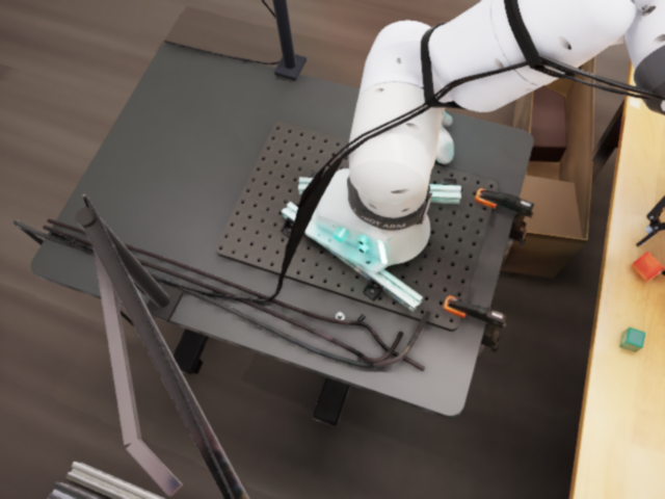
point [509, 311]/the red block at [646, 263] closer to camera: The red block at [646, 263]
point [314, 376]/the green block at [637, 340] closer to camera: The green block at [637, 340]
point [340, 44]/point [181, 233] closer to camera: Point [181, 233]
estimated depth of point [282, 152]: 1.20m
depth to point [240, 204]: 1.15m
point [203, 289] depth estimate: 1.10m
